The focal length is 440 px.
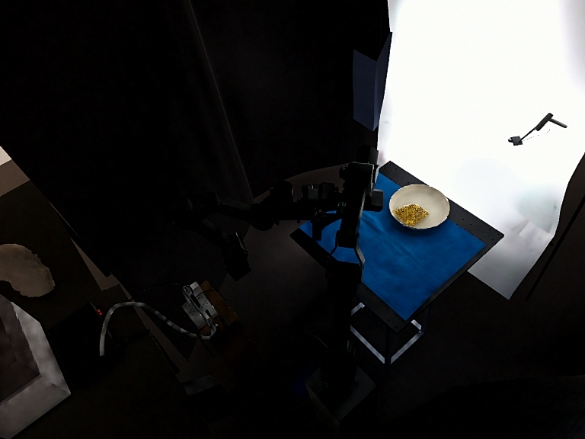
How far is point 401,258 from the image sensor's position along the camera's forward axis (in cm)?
141.0

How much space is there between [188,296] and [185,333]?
143 millimetres

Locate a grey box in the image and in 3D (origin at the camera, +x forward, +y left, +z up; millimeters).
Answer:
(53, 392), at (1232, 671, -487)

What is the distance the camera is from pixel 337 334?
107.1 cm

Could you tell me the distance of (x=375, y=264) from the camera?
55.51 inches

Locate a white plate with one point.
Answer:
[402,197]

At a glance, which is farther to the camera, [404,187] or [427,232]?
[404,187]

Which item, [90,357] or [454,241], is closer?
[90,357]

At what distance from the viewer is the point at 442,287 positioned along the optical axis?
1.33 m

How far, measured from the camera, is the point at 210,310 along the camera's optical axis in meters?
1.68

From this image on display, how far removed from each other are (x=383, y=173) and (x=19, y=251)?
4.170 feet

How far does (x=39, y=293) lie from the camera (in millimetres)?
1480

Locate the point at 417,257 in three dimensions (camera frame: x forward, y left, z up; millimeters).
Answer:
(1405, -399, -121)

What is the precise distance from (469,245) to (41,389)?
4.337ft

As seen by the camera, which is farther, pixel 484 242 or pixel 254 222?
pixel 484 242

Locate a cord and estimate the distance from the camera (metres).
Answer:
[126, 304], 1.413 metres

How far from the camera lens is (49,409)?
4.140 ft

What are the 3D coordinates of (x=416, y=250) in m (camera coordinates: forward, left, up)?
(1.422, -0.401, -0.100)

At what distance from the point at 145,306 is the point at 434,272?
94.3 cm

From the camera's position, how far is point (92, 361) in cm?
130.0
